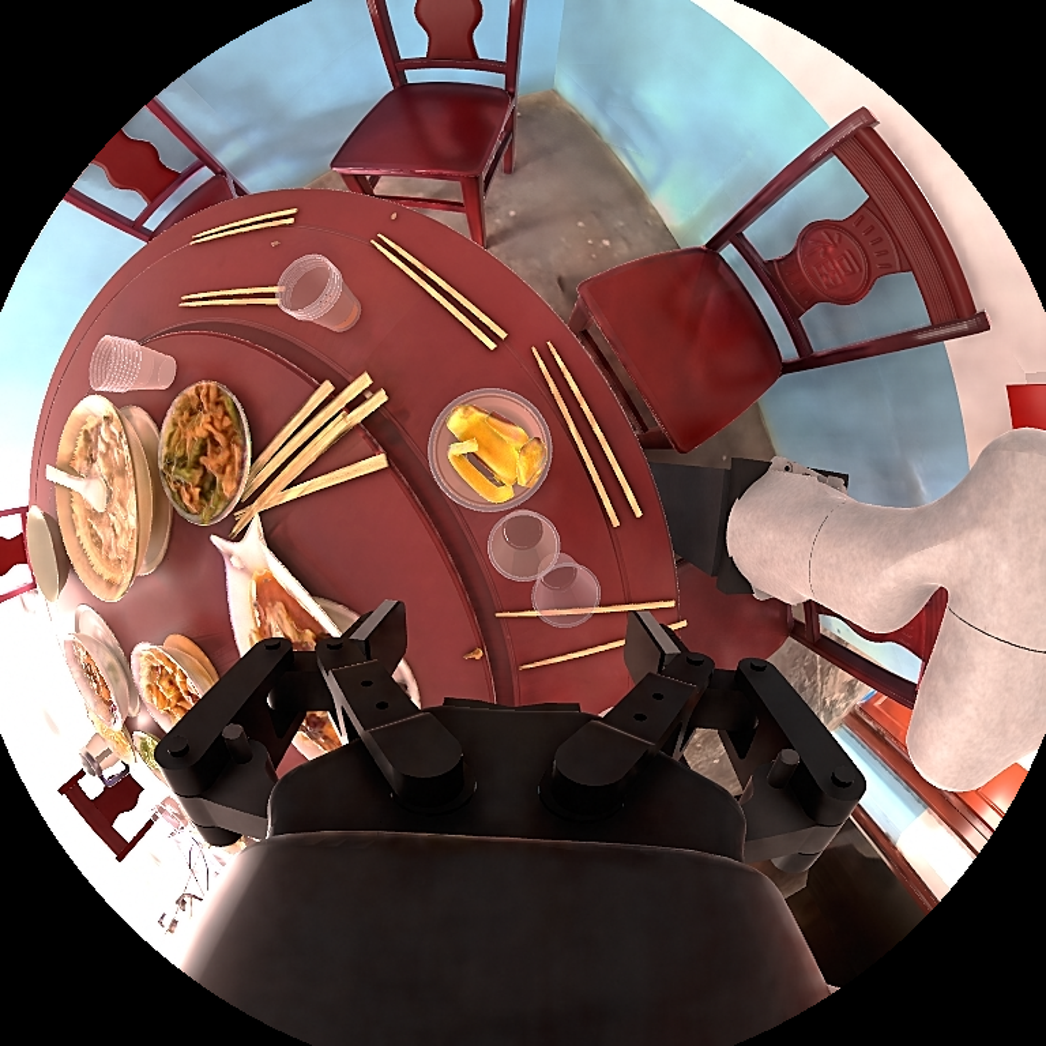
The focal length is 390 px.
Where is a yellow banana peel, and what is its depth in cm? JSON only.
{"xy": [526, 462], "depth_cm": 36.2}
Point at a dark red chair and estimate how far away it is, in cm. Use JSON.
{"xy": [236, 188], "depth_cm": 67.8}
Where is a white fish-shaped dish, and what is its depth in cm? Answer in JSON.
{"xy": [254, 545], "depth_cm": 37.7}
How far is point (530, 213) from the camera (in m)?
1.02
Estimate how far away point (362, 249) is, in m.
0.38
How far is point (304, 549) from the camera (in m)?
0.41
